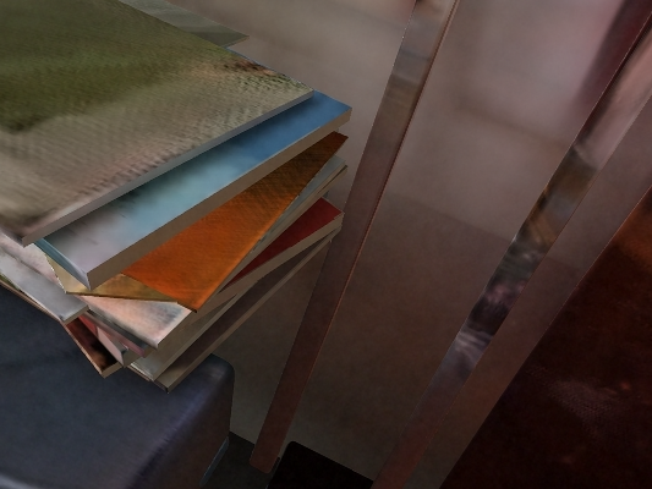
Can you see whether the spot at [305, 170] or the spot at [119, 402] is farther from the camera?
The spot at [305, 170].
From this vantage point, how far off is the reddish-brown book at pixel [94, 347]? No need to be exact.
9 inches.
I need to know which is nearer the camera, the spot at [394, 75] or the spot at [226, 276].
The spot at [226, 276].
